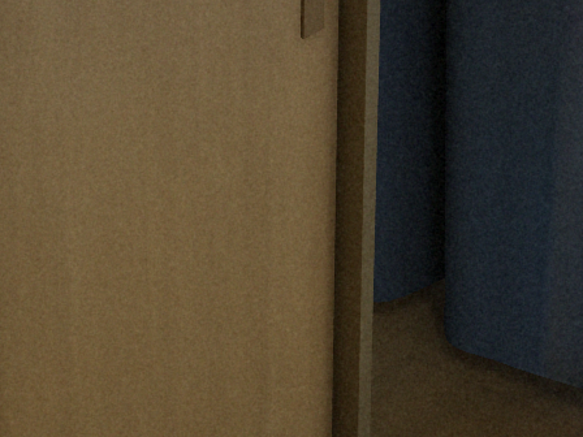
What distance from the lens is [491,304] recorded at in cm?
233.0

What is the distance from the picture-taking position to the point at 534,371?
233.3cm

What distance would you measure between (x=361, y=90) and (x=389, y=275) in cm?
48.1

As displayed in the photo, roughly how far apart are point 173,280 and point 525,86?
17.64 inches

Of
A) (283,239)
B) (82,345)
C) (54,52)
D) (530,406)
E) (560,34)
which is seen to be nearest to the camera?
(54,52)

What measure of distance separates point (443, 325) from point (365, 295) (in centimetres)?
39.6

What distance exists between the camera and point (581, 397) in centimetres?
233.9

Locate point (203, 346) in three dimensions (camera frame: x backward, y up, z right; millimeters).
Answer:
(-1948, -92, -63)

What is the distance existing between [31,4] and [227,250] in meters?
0.317

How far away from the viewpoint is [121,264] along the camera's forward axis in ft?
6.032

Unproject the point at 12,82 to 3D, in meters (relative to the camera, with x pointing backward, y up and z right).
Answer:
(-1.689, 0.084, -0.173)

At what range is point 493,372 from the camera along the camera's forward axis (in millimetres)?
2373

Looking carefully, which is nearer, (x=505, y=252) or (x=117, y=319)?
(x=117, y=319)

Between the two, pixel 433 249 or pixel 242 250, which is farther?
pixel 433 249

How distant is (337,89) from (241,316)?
0.180 meters

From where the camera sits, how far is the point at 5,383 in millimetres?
1778

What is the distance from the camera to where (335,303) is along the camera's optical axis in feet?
6.797

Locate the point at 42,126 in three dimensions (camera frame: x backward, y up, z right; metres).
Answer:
(-1.726, 0.058, -0.158)

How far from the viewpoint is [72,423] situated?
1850mm

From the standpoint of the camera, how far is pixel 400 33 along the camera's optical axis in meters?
2.324

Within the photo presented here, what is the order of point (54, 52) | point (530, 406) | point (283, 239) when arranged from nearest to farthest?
1. point (54, 52)
2. point (283, 239)
3. point (530, 406)

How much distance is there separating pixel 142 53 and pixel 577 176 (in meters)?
0.556

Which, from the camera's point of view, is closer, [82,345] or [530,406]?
[82,345]
